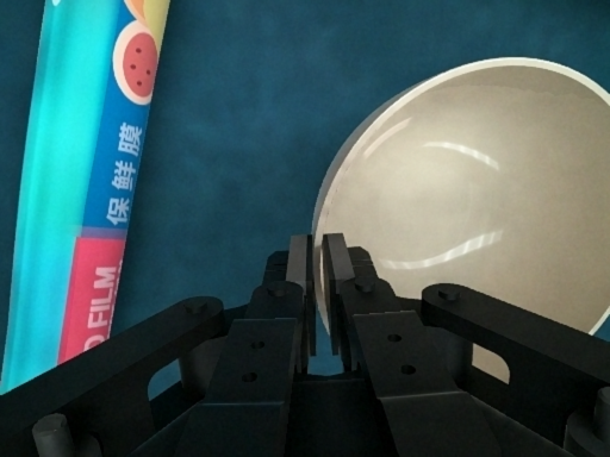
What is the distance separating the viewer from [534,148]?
7.60 inches

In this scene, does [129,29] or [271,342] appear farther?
[129,29]

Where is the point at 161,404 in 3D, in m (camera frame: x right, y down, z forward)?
(-0.032, 0.039, 0.108)

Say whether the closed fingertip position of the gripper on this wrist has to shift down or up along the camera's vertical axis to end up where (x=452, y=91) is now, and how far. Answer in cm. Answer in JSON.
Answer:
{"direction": "up", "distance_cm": 6.3}

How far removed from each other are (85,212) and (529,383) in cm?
18.4

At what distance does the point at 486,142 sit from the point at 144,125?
149 millimetres

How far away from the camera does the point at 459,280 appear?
218 mm

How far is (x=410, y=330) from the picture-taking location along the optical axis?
0.09 m

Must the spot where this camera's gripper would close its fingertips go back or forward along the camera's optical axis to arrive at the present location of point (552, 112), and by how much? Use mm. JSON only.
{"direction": "forward", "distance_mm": 20}

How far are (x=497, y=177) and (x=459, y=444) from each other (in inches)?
6.75

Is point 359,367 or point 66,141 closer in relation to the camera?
point 359,367

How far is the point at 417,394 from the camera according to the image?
0.07 metres

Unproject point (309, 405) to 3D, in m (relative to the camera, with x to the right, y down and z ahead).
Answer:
(0.001, 0.028, 0.078)

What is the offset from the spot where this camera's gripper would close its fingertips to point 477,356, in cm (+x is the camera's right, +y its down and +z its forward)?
(6.4, 3.8, 4.1)

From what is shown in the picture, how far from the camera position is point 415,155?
0.668ft

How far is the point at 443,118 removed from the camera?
19.3 cm

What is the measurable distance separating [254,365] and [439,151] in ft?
0.50

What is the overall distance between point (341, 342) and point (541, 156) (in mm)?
127

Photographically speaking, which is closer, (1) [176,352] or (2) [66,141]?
(1) [176,352]

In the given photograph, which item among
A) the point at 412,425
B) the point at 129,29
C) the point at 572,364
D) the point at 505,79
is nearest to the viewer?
the point at 412,425

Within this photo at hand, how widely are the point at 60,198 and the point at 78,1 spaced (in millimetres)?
78

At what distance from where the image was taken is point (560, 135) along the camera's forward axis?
18.0 centimetres

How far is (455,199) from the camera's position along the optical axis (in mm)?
215

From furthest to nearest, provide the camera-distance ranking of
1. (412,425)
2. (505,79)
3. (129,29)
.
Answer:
(129,29) > (505,79) > (412,425)

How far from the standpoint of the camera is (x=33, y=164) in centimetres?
20.3

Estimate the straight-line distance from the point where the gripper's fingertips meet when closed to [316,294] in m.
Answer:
0.007

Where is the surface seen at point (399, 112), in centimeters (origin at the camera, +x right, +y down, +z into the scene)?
(3.5, -4.3, 18.0)
